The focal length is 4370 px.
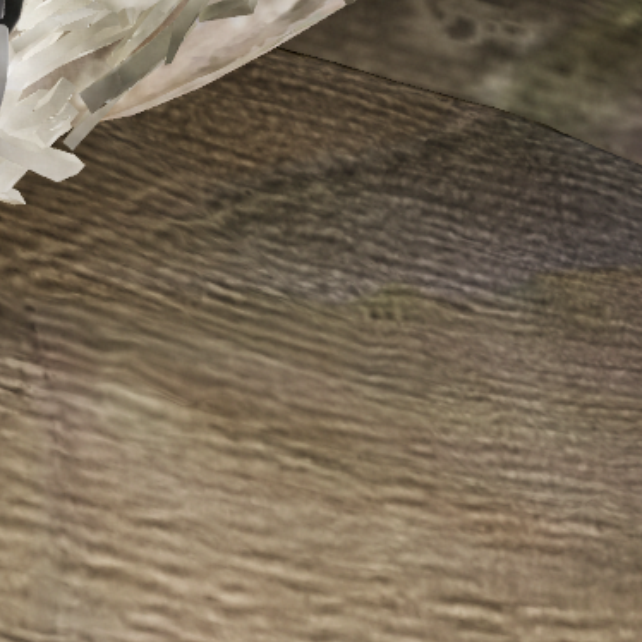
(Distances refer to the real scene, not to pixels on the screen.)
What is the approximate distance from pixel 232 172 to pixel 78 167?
0.060 m

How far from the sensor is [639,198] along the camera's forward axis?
0.658 meters

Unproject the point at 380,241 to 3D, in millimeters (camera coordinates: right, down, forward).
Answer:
(8, -11, 614)

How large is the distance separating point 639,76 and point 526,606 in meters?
0.147

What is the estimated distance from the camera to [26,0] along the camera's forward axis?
0.543 m

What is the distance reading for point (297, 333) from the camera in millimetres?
582

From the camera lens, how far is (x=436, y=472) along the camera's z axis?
56.6cm

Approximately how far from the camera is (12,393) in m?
0.543

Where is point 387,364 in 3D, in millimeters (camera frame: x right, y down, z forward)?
(9, 6, 585)

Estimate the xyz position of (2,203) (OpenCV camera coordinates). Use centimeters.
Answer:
(-4.2, -1.5, 57.4)

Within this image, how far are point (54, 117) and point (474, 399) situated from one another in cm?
7.2

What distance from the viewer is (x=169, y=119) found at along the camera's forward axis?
2.032 ft

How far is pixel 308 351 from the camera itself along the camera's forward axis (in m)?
0.579

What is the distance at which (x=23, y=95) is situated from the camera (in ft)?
1.829

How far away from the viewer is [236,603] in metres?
0.536
